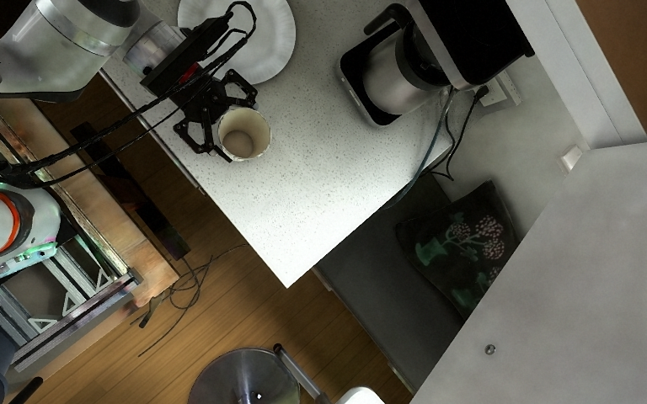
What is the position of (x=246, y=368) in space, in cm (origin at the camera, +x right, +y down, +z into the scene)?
(-34.0, 73.5, 162.7)

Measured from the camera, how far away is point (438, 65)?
0.58m

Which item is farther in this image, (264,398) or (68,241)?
(264,398)

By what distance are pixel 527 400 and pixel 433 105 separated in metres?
0.74

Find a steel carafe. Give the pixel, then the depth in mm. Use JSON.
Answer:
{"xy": [384, 62], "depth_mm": 677}

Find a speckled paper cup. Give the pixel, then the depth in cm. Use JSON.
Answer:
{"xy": [247, 138], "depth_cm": 72.2}

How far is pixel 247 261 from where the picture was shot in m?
1.65

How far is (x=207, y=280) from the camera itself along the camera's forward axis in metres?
1.60

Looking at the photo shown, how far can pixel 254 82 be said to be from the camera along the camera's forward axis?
737 mm

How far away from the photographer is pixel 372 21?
0.68 metres

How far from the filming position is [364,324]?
4.095 feet

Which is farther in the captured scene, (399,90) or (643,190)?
(399,90)

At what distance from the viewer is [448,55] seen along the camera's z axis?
498 mm

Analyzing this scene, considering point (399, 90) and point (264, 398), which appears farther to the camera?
point (264, 398)

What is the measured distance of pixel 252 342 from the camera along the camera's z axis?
1659 mm

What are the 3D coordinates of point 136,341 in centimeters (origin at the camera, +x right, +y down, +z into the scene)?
(-77.5, 57.7, 152.4)

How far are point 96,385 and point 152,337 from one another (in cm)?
26.6

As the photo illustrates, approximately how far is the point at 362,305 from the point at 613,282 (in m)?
1.05

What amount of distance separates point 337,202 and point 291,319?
1.07 m
